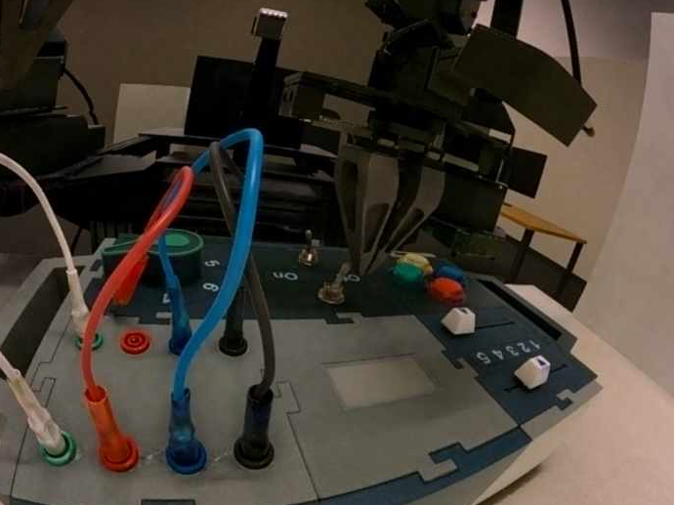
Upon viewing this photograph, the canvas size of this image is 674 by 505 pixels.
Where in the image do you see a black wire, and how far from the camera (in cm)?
(268,348), 6.6 cm

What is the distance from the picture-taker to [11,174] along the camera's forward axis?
19.8cm

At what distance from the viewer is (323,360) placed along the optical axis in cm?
14.5

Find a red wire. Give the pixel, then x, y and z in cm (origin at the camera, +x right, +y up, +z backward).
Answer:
[124, 270], at (-4.0, -0.3, -5.2)

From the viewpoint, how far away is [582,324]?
1.489ft

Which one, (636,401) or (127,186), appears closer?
(636,401)

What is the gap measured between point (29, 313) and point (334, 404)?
0.166 meters

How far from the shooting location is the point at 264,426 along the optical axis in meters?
0.081

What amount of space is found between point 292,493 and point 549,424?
0.127 meters

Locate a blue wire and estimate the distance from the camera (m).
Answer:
[182, 367], 0.067 m

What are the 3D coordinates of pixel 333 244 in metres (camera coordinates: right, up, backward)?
(-0.006, 0.014, -0.589)

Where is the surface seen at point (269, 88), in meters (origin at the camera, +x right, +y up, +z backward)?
(-0.098, 0.235, -0.417)

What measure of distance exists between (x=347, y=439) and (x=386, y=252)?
129 millimetres

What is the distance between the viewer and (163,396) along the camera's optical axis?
101 millimetres

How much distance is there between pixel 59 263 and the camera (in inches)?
6.12

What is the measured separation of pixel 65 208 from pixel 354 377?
1.791 feet

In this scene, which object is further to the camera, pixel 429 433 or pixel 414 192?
pixel 414 192

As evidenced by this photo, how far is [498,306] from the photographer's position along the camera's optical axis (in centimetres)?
24.4

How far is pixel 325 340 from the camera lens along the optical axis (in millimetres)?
160
